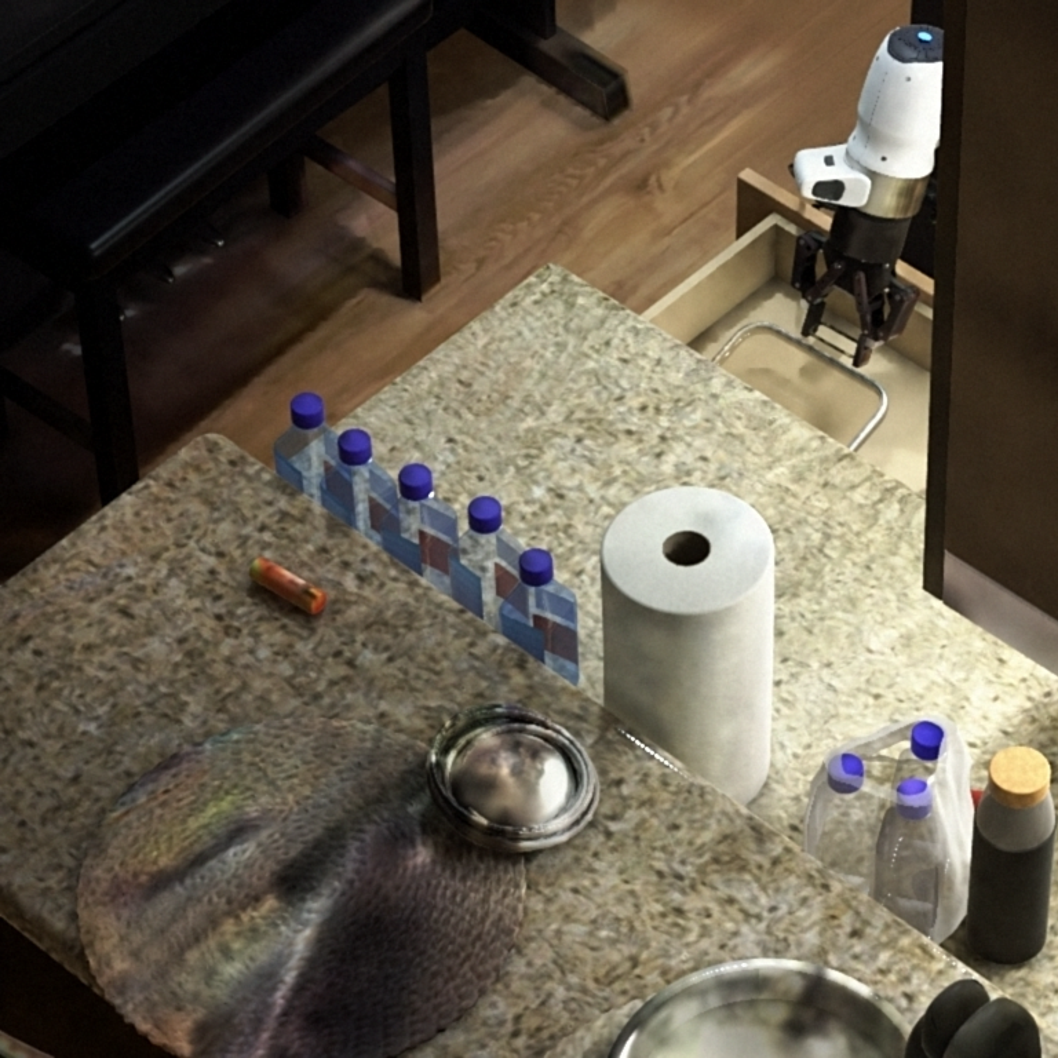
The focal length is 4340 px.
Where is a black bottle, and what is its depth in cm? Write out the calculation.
Position in the image: (1002, 858)
Edges: (969, 872), (1052, 879)
Apparent size = √((1052 − 969)² + (879 − 872)²) = 83 px
Real size ≈ 7.0 cm
Depth = focal length × real size / apparent size = 4340 × 7.0 / 83 = 366.0 cm
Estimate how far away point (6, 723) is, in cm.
380.2
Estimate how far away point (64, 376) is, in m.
5.45
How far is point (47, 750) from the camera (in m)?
3.78
